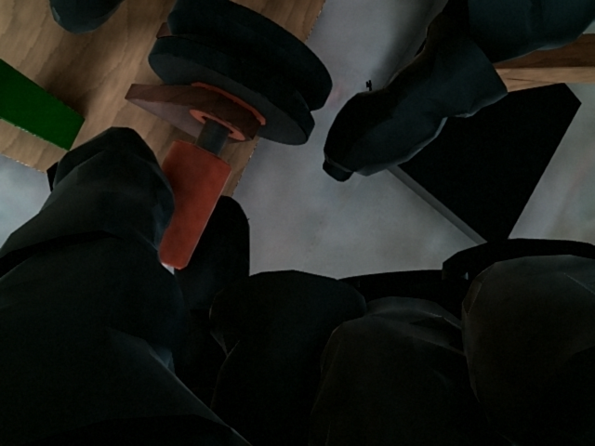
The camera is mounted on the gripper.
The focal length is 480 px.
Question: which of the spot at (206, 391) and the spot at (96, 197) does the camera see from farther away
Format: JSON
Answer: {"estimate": "spot at (206, 391)"}

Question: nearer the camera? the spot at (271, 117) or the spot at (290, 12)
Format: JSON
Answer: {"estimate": "spot at (271, 117)"}

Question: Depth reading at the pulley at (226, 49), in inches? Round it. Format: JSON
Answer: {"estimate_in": 4}

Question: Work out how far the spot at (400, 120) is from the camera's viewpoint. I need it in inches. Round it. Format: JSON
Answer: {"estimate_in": 4}

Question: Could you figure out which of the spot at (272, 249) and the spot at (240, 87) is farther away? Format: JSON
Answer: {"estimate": "spot at (272, 249)"}

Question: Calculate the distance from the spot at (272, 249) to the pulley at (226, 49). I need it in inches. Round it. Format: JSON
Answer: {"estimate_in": 3}

